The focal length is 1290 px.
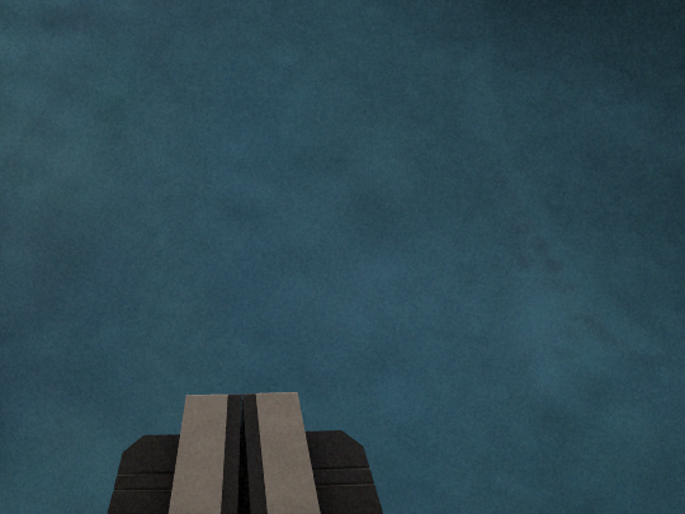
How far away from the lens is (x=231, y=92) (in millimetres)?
368

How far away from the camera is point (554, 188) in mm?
357

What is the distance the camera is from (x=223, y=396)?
15.5cm

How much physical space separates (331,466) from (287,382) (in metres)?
0.179

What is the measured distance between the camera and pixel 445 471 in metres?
0.314

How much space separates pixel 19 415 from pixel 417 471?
9.7 cm

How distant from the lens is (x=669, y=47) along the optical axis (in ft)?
1.259

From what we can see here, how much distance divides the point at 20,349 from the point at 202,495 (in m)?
0.207

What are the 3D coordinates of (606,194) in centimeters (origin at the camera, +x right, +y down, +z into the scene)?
(7.1, -1.7, 35.7)

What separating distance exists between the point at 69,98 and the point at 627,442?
0.177 metres

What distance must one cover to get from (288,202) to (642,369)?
10.0 centimetres

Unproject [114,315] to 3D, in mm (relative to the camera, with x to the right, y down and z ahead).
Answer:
(-58, 15, 330)

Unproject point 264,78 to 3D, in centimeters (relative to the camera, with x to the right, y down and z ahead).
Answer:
(-2.2, -5.2, 37.1)

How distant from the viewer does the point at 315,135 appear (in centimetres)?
36.2

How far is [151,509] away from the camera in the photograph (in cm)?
13.4

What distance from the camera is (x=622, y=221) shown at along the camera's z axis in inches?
13.88

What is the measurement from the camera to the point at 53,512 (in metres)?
0.304

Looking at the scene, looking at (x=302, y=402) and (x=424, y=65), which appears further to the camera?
(x=424, y=65)

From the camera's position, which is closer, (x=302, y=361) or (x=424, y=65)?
(x=302, y=361)

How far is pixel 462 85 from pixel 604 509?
12.6 centimetres
